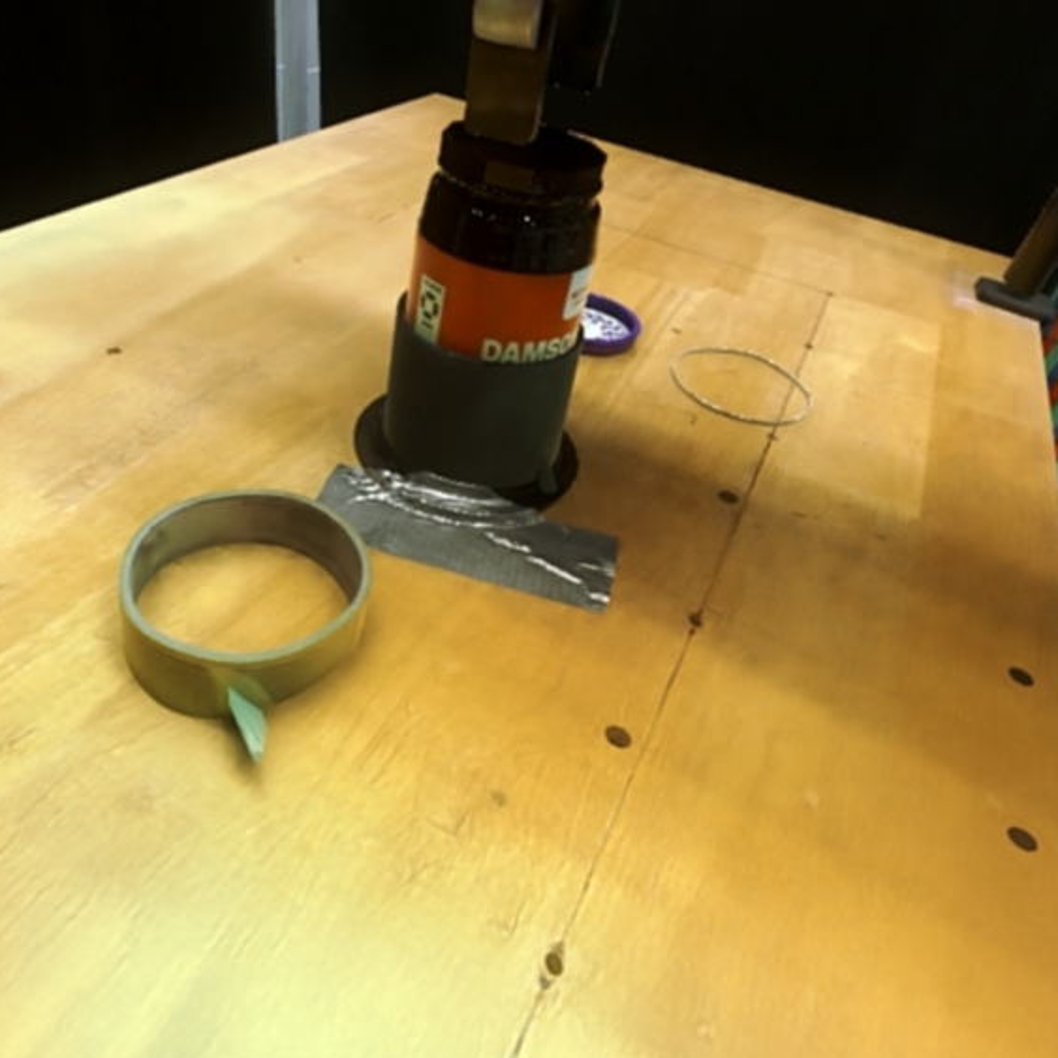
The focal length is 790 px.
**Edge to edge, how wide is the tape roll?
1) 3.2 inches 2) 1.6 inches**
1)

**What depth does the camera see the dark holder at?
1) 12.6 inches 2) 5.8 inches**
1)

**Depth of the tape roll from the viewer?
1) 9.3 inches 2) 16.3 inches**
1)

